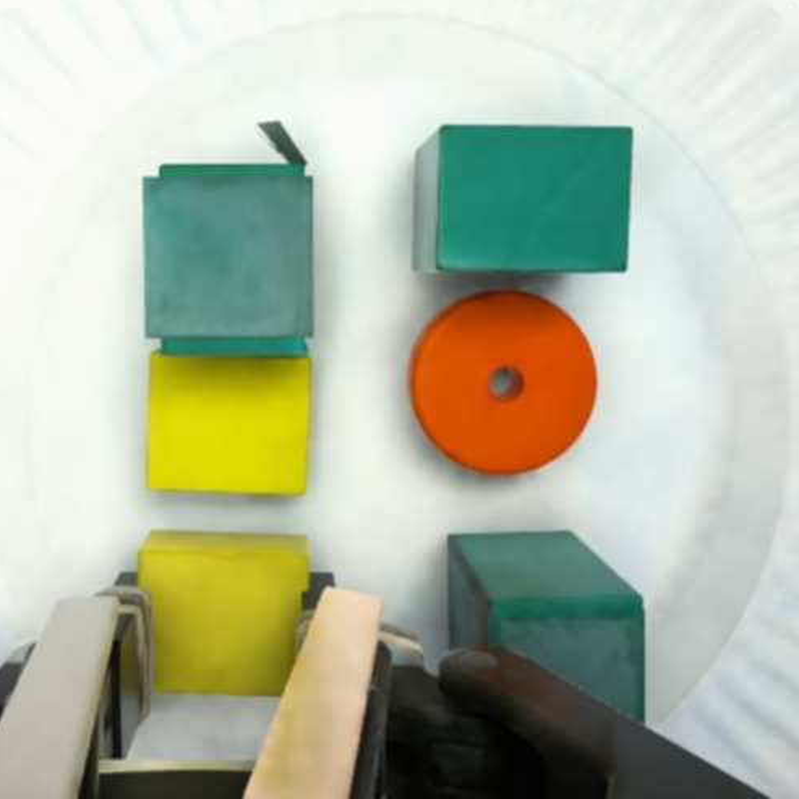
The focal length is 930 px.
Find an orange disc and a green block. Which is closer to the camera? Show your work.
Orange disc: at (462, 346), depth ~ 18.2 cm
Green block: at (491, 188), depth ~ 15.8 cm
Compare the depths: 15.8 < 18.2
Answer: green block
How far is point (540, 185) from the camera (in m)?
0.16
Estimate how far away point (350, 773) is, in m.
0.10
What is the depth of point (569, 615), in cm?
15.5
